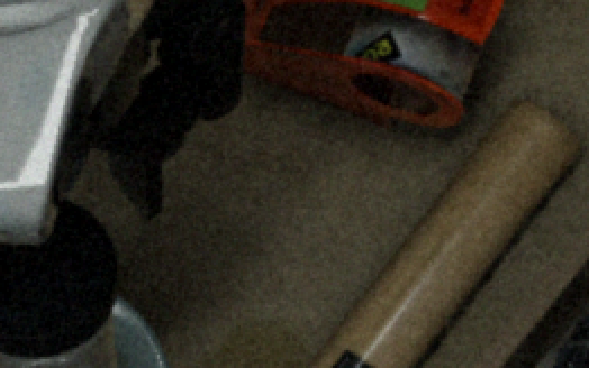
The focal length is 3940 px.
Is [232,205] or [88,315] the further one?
[232,205]

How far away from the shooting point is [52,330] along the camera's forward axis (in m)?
1.172

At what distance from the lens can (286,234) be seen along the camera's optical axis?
1.324 meters

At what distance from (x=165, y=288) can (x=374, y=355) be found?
0.076 meters

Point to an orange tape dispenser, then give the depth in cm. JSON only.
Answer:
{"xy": [408, 14], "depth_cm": 127.1}

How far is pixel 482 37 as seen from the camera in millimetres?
1274

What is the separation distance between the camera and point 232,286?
131.8 centimetres

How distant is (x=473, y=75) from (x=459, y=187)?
4.9 cm

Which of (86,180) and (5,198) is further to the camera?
(86,180)

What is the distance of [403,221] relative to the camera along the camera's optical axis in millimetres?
1328

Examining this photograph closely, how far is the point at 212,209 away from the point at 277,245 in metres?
0.025

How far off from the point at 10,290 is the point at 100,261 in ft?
0.094

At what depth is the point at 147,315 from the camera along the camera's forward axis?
4.306ft

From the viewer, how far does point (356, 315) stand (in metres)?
1.300

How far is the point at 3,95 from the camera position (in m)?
0.983

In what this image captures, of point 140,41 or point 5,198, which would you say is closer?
point 5,198

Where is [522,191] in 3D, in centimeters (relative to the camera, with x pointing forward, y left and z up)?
(131.4, -7.6, -0.3)

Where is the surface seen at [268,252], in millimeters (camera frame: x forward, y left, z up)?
(1322, 9, -23)
